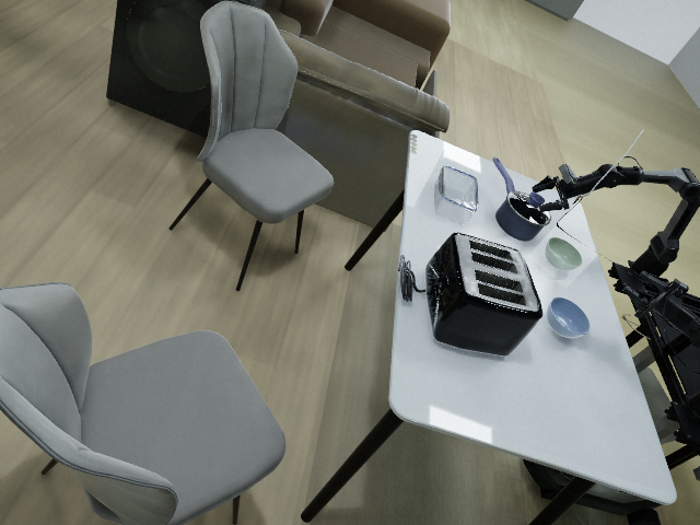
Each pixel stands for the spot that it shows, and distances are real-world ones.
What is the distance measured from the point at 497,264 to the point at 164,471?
0.943 meters

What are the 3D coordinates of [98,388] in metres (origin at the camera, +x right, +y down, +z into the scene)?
(-0.576, 0.290, 1.278)

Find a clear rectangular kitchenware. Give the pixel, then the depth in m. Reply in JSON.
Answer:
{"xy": [454, 178], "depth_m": 1.838}

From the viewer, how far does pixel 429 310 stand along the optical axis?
1.440 m

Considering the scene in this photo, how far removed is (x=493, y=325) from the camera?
1.352 meters

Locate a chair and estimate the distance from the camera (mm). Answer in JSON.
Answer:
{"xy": [186, 413], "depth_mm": 1310}

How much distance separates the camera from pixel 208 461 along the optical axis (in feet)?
4.112

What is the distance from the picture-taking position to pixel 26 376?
0.926 meters

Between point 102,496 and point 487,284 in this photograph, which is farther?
point 487,284

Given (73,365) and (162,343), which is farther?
(162,343)

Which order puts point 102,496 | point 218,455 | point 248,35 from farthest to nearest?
point 248,35
point 218,455
point 102,496

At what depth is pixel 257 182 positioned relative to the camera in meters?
2.002

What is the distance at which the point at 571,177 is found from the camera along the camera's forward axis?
172.7 centimetres

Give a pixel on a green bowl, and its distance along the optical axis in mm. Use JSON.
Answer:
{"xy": [562, 253], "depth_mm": 1889}

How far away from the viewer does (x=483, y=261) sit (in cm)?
145.6

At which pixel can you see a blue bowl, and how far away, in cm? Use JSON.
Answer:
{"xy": [569, 321], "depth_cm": 165.6}

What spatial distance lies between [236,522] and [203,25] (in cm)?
155.4

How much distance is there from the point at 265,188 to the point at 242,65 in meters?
0.469

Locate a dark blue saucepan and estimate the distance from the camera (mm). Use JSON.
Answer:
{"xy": [512, 229], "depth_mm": 1846}

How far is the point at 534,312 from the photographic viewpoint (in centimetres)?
135.5

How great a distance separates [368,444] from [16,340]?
2.949 feet

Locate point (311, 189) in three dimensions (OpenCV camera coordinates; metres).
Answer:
(-0.147, -0.275, 2.103)
